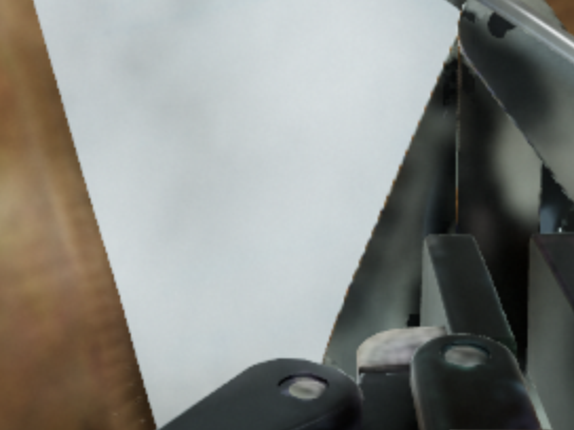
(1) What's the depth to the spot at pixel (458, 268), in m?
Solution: 0.154 m
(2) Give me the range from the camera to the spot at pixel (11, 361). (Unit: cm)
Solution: 21.2 cm
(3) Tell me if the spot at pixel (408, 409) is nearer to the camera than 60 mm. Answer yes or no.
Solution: No
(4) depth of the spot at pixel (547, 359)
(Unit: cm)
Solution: 15.6 cm
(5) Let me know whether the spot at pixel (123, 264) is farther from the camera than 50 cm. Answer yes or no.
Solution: No
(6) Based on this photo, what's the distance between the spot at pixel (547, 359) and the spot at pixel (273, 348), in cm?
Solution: 8.1 cm
